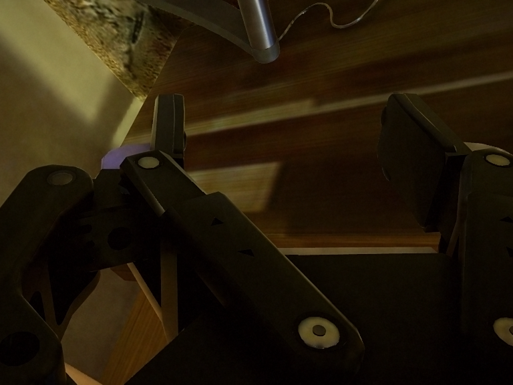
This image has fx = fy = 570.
What advance is still needed to bring the fingertips level with the wavy metal wire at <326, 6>? about 0.39 m
What is the depth value of the spot at <451, 19>? about 0.43 m
fingertips—the spot at <452, 87> distance? about 0.28 m
How far from the tips of my gripper is the spot at <223, 63>? about 0.45 m
Relative to my fingertips, how far to the side is the wavy metal wire? right 0.11 m
Left or right: which way must the jaws travel to line up with the spot at <451, 19>? right
